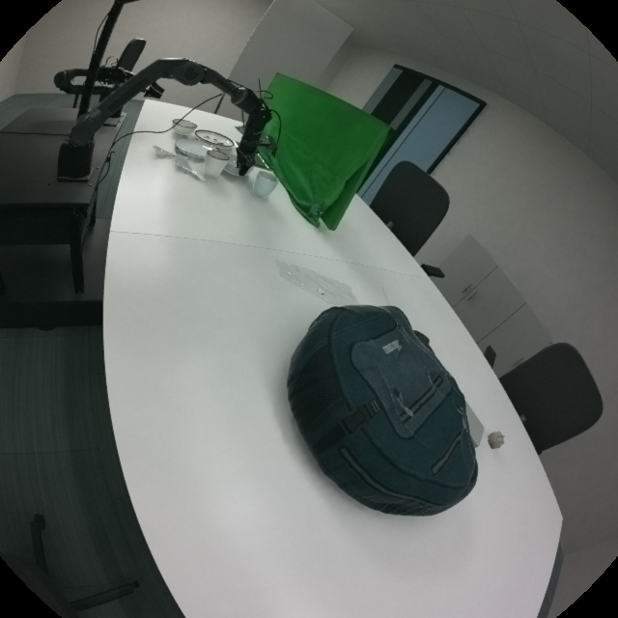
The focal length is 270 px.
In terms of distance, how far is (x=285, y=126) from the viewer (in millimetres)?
1019

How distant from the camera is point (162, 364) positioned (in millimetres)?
341

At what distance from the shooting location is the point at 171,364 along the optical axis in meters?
0.35

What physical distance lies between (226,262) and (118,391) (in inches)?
13.53

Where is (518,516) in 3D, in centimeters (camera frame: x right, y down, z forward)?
(62.2, 61.6, 46.8)

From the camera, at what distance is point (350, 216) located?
1.15 meters

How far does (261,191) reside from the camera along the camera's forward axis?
0.79m

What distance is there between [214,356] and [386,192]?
146.4cm

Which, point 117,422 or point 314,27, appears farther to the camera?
point 314,27

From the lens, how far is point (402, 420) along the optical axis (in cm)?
33.1

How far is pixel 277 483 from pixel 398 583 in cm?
28.1

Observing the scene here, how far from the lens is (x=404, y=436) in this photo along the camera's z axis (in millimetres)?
325

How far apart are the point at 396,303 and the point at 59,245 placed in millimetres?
1425

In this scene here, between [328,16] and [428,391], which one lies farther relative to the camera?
[328,16]

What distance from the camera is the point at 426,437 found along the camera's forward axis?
0.34 m

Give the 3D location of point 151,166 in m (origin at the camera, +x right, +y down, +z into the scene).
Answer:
(-0.467, -0.421, 0.635)

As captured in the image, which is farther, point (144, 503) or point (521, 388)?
point (521, 388)
